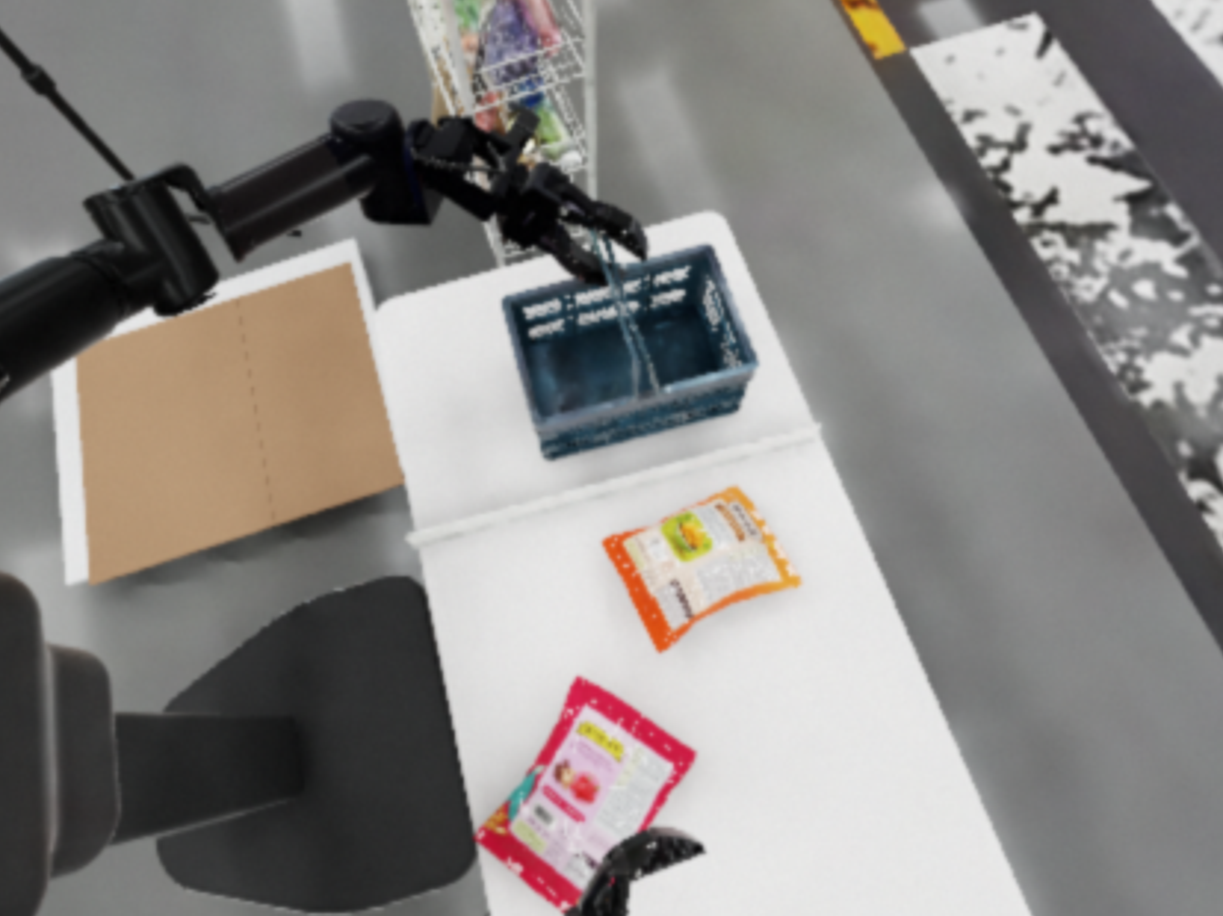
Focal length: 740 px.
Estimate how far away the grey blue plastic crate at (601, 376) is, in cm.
113.5
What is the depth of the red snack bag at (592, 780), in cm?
85.6
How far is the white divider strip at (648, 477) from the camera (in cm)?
105.3
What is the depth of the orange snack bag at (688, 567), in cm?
102.0
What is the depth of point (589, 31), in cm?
137.0
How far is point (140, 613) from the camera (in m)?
1.840
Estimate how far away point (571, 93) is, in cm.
231.2
